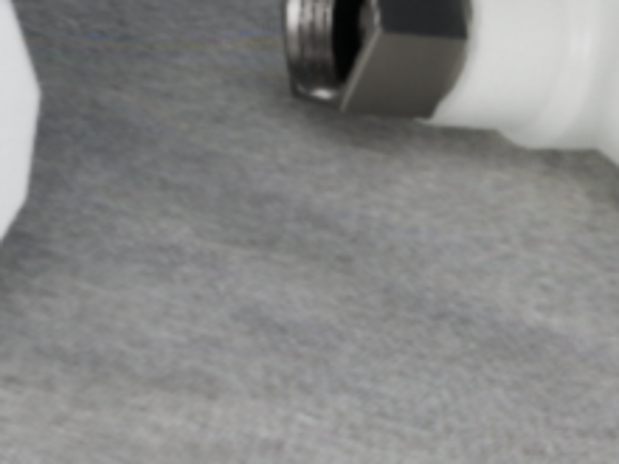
Compute the depth of the white tee pipe seen at (614, 43) in camera coordinates.
694 mm

Report the depth value at the surface at (530, 237).
672 mm

Judging from the image, how far is the white tee pipe seen at (614, 43) from the surface at (479, 288)?
58 mm

